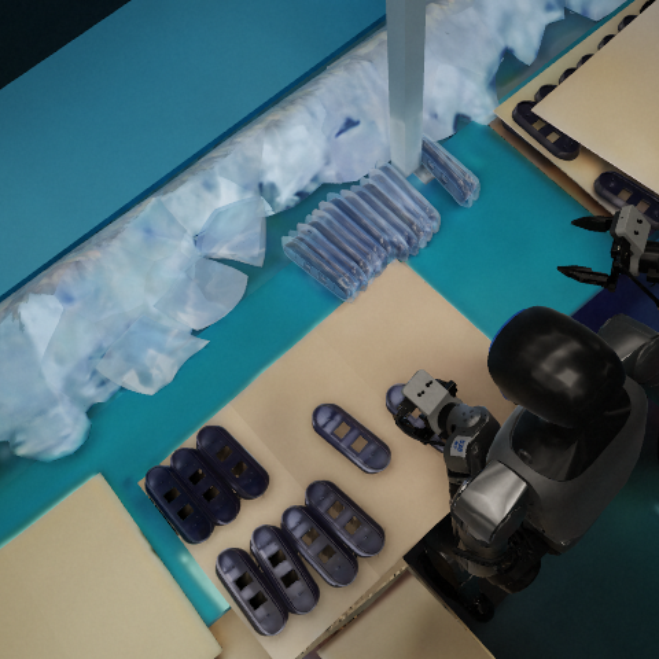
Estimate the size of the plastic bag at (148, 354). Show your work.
True span ≈ 14.0 cm
Endpoints: (119, 385), (174, 328)
Span in the image = √((174 - 119)² + (385 - 328)²) = 79 px
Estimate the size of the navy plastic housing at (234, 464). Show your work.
True span ≈ 15.4 cm
Endpoints: (201, 429), (262, 494)
Span in the image = √((262 - 201)² + (494 - 429)²) = 89 px
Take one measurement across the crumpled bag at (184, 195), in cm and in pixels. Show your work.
True span ≈ 11.9 cm
Endpoints: (166, 216), (208, 168)
Span in the image = √((208 - 166)² + (216 - 168)²) = 64 px
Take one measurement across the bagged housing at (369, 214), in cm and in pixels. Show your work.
True span ≈ 16.9 cm
Endpoints: (347, 189), (407, 257)
Span in the image = √((407 - 347)² + (257 - 189)²) = 91 px
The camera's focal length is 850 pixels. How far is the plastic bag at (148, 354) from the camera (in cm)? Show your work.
Depth = focal length × true span / span in the image = 850 × 14.0 / 79 = 150.6 cm
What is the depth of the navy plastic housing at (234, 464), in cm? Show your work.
Depth = focal length × true span / span in the image = 850 × 15.4 / 89 = 147.1 cm
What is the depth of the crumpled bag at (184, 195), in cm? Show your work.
Depth = focal length × true span / span in the image = 850 × 11.9 / 64 = 158.0 cm
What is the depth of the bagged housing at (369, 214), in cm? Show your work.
Depth = focal length × true span / span in the image = 850 × 16.9 / 91 = 157.9 cm
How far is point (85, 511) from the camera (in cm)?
142.4
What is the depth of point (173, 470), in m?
1.413
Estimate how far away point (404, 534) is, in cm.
135.5
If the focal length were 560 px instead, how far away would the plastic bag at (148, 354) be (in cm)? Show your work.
Depth = focal length × true span / span in the image = 560 × 14.0 / 79 = 99.2 cm
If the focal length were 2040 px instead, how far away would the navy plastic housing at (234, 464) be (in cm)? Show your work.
Depth = focal length × true span / span in the image = 2040 × 15.4 / 89 = 353.0 cm
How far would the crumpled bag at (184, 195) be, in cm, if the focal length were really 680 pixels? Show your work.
Depth = focal length × true span / span in the image = 680 × 11.9 / 64 = 126.4 cm
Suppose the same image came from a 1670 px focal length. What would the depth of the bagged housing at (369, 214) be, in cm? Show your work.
Depth = focal length × true span / span in the image = 1670 × 16.9 / 91 = 310.1 cm
